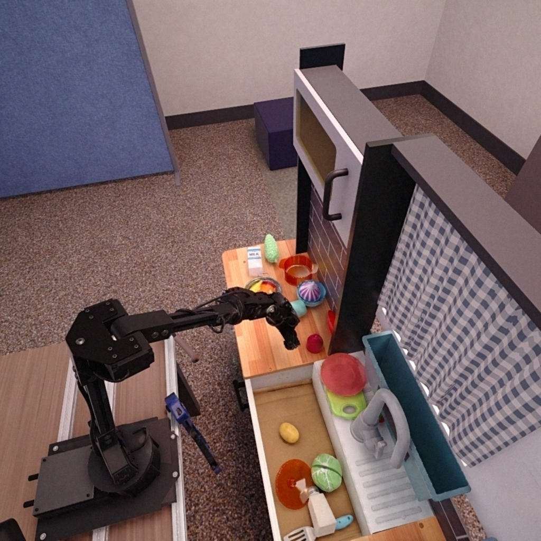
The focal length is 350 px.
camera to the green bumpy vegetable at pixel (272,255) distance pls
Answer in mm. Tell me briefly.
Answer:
About 968 millimeters from the camera.
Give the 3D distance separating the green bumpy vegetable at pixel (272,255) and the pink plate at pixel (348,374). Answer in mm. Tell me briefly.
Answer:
Close to 372 millimeters.
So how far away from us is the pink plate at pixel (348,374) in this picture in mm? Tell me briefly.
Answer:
Somewhere near 761 millimeters.
